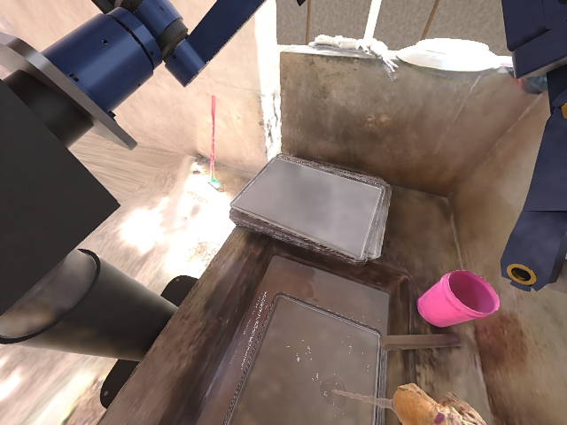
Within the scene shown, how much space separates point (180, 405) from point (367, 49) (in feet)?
3.278

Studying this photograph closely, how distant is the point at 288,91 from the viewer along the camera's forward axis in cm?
69.6

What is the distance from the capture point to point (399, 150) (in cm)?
69.3

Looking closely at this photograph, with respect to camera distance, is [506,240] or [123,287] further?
[506,240]

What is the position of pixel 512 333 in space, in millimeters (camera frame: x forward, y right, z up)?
(383, 446, -235)

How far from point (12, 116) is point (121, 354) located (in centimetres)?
50.1

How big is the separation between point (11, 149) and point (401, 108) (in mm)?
802

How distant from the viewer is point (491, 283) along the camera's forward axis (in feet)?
1.511

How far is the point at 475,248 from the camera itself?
541mm

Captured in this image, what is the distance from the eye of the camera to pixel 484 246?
1.682 feet

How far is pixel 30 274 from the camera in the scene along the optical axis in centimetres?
25.0

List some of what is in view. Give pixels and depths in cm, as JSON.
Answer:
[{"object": "flat grey-brown strip", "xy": [445, 341], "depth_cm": 45.4}, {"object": "crumpled white sack", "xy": [374, 48], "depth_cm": 52.8}, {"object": "white tub cover", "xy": [425, 57], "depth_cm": 48.3}, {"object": "dark brown sink surround", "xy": [189, 400], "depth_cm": 41.0}, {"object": "tray", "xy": [374, 254], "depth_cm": 54.5}, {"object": "pink cup", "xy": [449, 308], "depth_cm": 40.5}]

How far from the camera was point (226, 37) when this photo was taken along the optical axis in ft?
1.195

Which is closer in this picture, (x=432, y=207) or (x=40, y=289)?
(x=40, y=289)

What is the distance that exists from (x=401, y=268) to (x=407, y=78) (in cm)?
53.6

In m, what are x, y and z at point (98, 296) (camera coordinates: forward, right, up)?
(0.348, -0.327, -0.148)

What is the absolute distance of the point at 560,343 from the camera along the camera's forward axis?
30.8 cm

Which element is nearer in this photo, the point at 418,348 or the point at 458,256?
the point at 418,348
